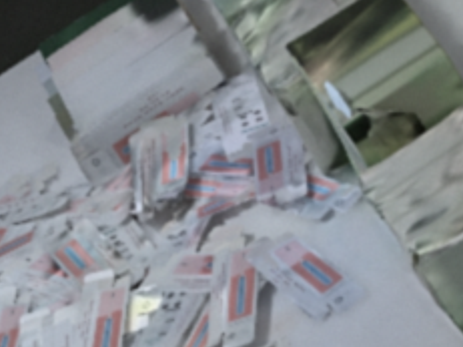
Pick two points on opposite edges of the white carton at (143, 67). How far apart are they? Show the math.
Real span ~ 22.8 cm
Opposite edges: (68, 110), (200, 36)
Span in the image = sqrt((200 - 68)**2 + (110 - 36)**2) = 151 px
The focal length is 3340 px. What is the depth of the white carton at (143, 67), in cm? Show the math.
Depth = focal length * real span / span in the image = 3340 * 22.8 / 151 = 504.3 cm
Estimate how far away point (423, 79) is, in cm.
425.7
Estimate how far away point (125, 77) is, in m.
4.979
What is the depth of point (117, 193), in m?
4.830
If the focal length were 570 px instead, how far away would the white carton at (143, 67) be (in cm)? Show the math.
Depth = focal length * real span / span in the image = 570 * 22.8 / 151 = 86.1 cm
